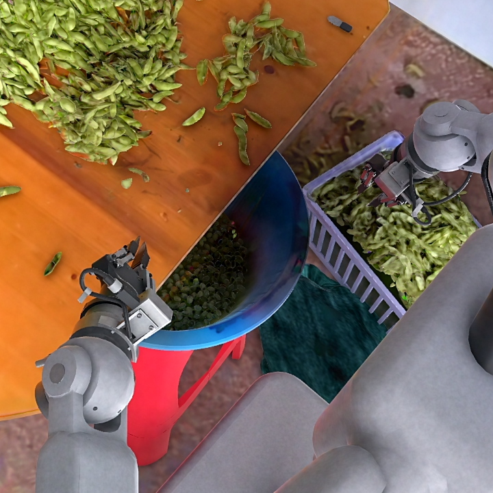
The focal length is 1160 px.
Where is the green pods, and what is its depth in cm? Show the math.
Pixel: (234, 92)
Opposite edges: (205, 58), (243, 98)
Size in pixels = √((243 - 205)² + (98 - 58)²) = 55 px
Actual size ≈ 8.2 cm
Depth = focal length × actual size / size in pixels = 1160 × 8.2 / 55 = 172.9 cm
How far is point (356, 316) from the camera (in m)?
2.374
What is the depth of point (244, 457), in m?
1.985
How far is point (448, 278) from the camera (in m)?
1.154
